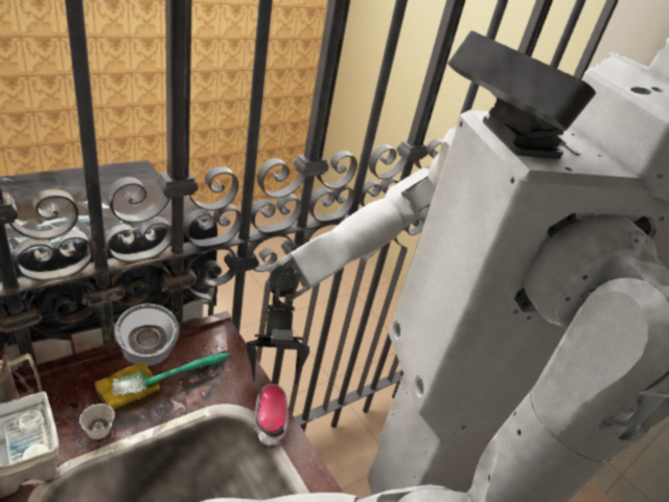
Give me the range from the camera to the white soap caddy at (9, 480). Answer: about 34.4 in
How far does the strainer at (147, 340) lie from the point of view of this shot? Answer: about 44.9 in
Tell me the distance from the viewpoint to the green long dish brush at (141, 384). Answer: about 42.6 in
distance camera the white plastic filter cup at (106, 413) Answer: about 40.8 in
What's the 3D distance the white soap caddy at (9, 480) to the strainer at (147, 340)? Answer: about 13.9 in
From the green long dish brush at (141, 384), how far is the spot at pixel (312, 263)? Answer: about 17.1 in
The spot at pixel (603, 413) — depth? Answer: about 21.8 in
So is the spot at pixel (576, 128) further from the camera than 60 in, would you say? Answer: no
